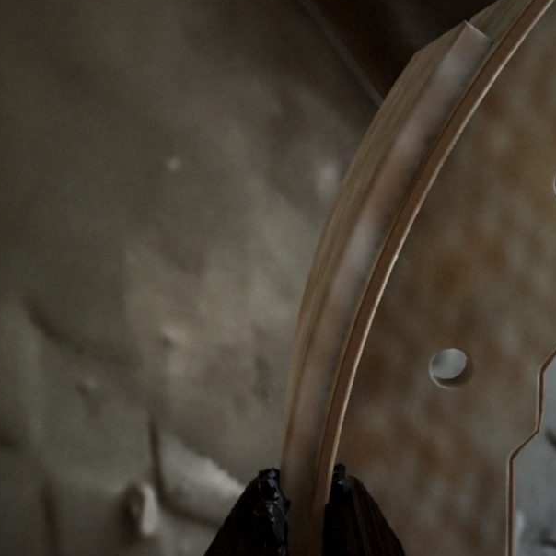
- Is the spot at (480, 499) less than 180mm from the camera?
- yep
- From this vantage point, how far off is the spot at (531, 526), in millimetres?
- Roughly 171mm from the viewpoint.
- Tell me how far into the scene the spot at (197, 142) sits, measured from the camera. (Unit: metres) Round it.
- That's 0.15m.
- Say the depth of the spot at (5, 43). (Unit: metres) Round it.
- 0.14m or so.
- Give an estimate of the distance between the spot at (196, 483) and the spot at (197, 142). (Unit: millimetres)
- Somewhere around 67mm.
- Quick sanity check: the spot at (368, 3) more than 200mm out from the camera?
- nope
